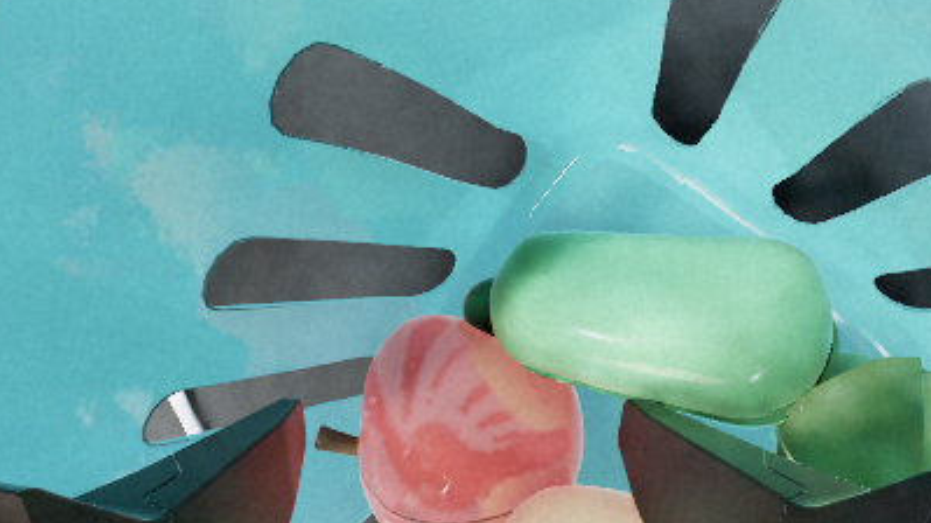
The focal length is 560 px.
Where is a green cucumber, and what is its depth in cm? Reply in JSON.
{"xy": [682, 309], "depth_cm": 9.7}
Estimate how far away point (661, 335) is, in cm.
9.7
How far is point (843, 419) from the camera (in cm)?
8.6
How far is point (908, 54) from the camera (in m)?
0.04
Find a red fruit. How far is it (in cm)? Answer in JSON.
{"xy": [439, 372], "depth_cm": 11.3}
